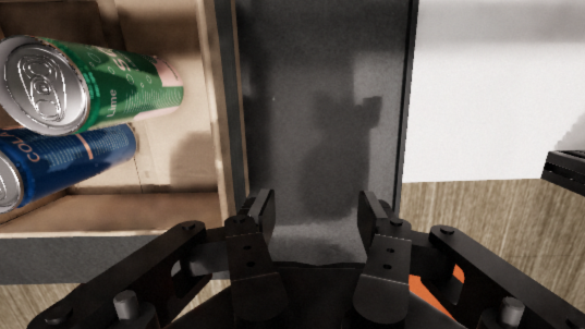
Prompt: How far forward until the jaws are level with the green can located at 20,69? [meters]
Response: 0.03 meters.

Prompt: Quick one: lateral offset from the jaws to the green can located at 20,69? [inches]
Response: Left 6 inches.

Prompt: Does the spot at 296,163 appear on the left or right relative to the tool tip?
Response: Left.

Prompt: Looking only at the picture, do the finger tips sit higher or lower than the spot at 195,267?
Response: Higher.

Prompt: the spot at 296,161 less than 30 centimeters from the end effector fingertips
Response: Yes.

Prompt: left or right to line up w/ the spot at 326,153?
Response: Right.

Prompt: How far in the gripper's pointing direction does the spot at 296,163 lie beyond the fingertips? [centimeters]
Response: 16 centimeters.

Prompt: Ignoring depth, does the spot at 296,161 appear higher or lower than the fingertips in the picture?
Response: Higher.

